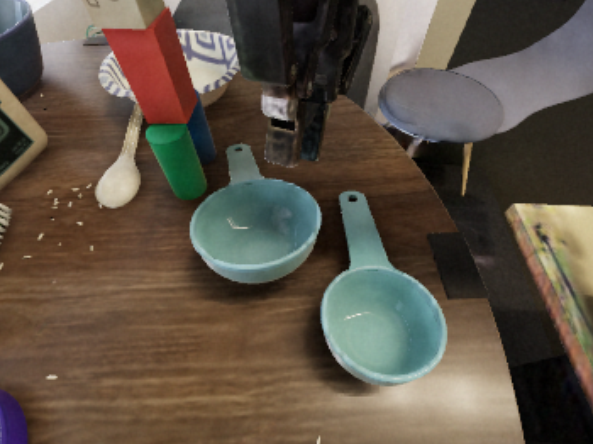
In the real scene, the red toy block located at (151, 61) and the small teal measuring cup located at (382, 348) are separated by 21 centimetres, point to point.
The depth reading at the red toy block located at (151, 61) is 16 centimetres.
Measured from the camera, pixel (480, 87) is 137 centimetres away.
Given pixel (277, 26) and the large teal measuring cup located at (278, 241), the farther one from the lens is the large teal measuring cup located at (278, 241).
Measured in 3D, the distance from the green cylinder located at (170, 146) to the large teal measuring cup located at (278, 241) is 10 centimetres.
